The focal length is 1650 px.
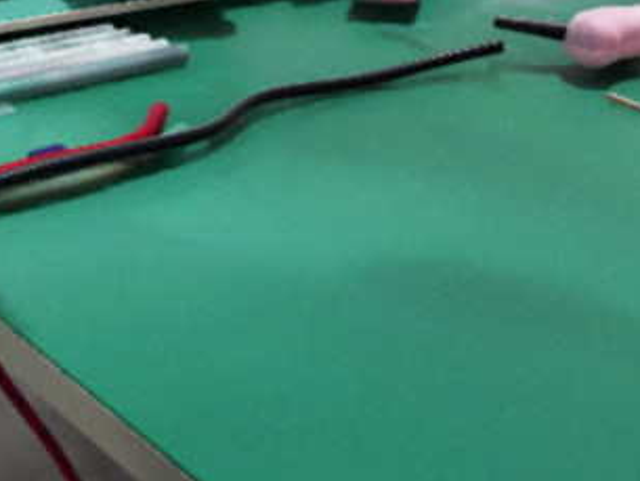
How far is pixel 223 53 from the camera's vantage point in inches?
26.51

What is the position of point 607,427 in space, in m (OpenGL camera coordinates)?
(0.075, -0.049, -0.434)

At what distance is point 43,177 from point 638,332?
0.653ft

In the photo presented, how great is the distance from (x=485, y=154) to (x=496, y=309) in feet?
0.38

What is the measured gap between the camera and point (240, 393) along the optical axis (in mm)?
442

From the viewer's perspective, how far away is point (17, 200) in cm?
53.4

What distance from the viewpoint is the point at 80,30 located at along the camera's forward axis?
669mm

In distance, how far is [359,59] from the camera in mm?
673

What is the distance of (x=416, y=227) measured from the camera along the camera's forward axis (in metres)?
0.54

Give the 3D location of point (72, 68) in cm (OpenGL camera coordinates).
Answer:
(-9.5, 6.6, -63.1)

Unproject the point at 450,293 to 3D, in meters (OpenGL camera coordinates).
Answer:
(0.039, -0.016, -0.497)

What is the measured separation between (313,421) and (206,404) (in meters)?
0.03

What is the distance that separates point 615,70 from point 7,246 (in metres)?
0.28

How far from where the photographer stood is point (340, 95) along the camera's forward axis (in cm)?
63.7

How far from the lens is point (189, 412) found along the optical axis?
43.3 centimetres

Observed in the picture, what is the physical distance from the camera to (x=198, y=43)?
0.68 metres
